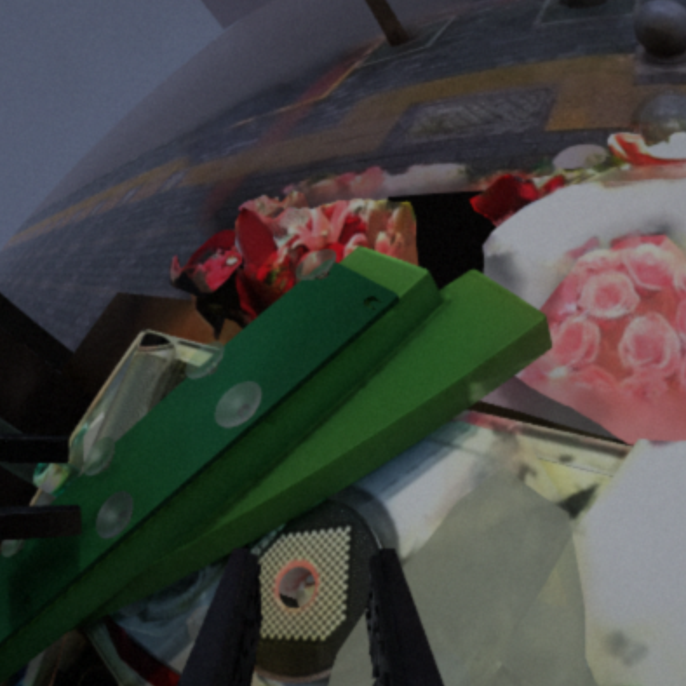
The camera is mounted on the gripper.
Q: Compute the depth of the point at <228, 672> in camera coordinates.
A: about 0.069 metres
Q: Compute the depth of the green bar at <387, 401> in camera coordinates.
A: about 0.372 metres
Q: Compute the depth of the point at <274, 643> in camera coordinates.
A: about 0.311 metres
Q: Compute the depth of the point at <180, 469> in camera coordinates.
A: about 0.353 metres
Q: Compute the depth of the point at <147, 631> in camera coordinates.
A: about 0.377 metres
